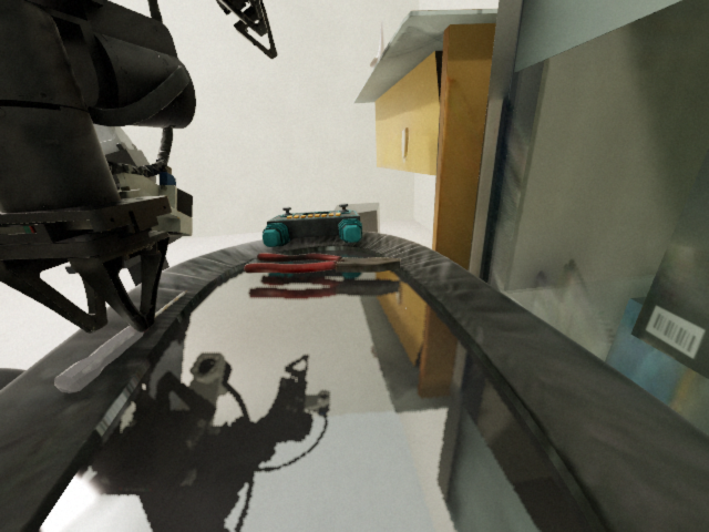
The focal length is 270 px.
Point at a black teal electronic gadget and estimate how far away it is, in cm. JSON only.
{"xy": [293, 226], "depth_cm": 45.0}
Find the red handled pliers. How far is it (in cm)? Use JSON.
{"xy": [368, 263], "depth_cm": 32.7}
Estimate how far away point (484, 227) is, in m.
0.344
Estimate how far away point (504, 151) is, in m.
0.299
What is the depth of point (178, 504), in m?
0.123
